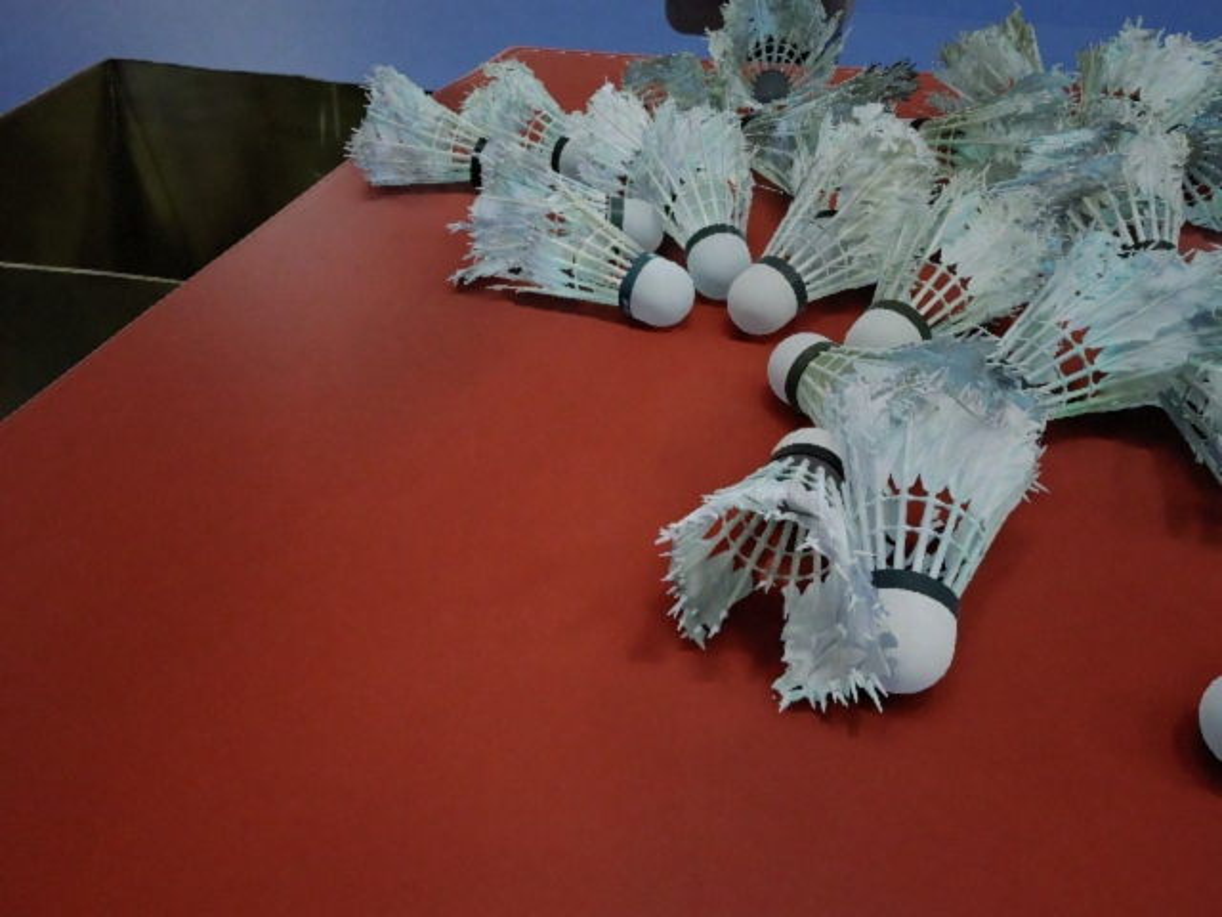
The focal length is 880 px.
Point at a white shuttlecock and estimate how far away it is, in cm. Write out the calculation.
Location: (976, 85)
Edge pixels: (941, 81), (1034, 32)
Size in the image = √((1034 - 941)² + (81 - 32)²) = 105 px
True size ≈ 5.2 cm
Depth = focal length · true size / size in the image = 880 · 5.2 / 105 = 43.6 cm
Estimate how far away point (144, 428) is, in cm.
31.8
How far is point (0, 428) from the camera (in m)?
0.323
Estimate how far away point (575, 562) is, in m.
0.260
